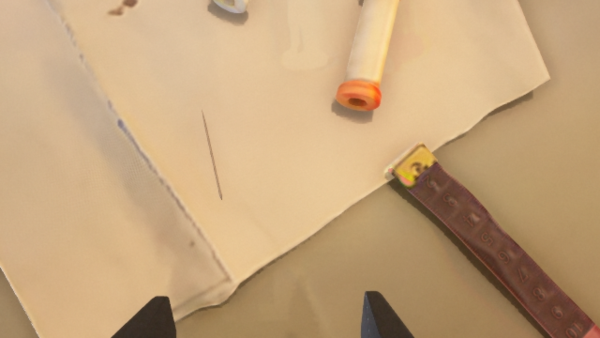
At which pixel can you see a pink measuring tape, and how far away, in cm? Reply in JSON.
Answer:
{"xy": [413, 166], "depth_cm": 18.0}

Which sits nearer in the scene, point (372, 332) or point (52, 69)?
point (372, 332)

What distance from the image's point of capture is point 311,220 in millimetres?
175

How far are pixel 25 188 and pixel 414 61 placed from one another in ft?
0.55

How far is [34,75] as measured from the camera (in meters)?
0.18

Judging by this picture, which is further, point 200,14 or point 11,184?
point 200,14

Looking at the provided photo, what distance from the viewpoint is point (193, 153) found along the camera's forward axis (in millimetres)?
176

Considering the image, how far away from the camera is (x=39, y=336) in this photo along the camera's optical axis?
15.6cm

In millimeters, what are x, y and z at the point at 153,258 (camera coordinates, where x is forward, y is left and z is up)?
(168, 56, -34)

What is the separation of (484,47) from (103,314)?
0.631 ft

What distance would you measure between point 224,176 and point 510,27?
0.14 m

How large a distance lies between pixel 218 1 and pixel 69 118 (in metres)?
0.08

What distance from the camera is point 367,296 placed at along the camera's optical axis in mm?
91

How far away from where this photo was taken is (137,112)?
175 mm

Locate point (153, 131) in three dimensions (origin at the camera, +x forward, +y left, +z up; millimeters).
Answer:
(174, 58, 15)

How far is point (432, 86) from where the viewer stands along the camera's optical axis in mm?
193

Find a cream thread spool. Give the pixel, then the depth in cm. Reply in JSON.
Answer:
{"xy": [365, 43], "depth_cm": 17.7}

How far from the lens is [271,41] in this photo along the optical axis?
191mm
